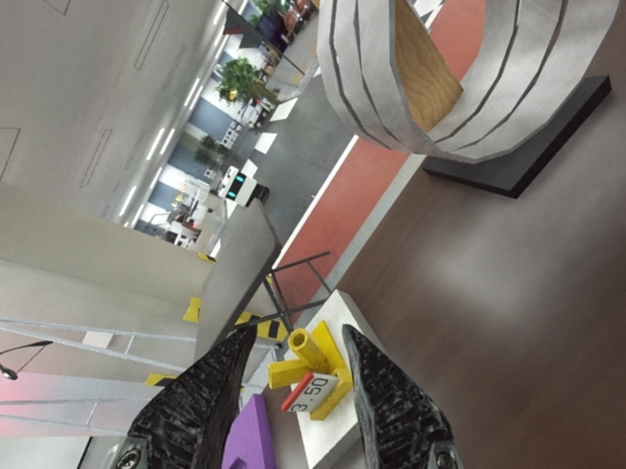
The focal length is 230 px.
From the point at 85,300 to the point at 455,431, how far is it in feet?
5.855

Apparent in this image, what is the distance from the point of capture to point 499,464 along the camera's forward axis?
0.131 meters

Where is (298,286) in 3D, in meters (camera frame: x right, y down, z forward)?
(-0.125, 0.455, 2.065)

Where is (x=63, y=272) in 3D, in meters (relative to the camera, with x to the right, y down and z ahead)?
(-1.304, 0.199, 1.231)

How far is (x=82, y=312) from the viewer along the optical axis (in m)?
1.315

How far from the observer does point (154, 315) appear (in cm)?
146.6

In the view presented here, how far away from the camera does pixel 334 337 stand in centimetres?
23.7

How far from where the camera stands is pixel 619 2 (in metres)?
0.123

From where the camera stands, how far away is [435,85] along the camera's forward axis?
19.8 centimetres

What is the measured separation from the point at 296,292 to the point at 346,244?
0.650m

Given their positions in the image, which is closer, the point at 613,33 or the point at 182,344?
the point at 613,33

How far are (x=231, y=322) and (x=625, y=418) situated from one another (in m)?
1.123

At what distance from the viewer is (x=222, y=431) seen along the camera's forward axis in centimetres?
8.5

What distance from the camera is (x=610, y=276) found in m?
0.128

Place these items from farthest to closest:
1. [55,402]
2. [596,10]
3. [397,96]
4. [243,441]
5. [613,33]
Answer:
[55,402] → [243,441] → [613,33] → [596,10] → [397,96]

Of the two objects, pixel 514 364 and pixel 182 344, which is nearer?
pixel 514 364

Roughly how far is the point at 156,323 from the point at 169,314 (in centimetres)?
9.3
